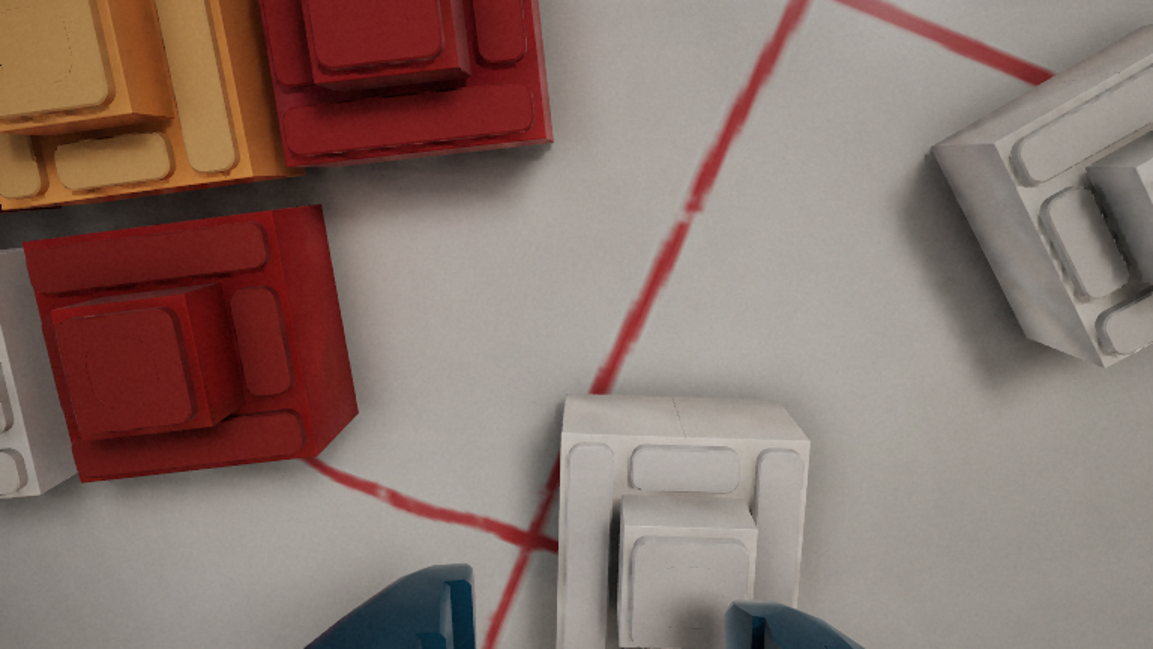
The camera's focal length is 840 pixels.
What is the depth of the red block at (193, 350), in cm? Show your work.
Physical size ~ 3.1 cm
Edge pixels: (177, 222), (208, 468)
Apparent size = sqrt((208 - 177)**2 + (468 - 222)**2) = 248 px
Distance = focal length * physical size / apparent size = 840 * 3.1 / 248 = 10.5 cm
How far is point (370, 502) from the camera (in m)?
0.131
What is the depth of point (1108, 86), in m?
0.098
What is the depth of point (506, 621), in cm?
13.4
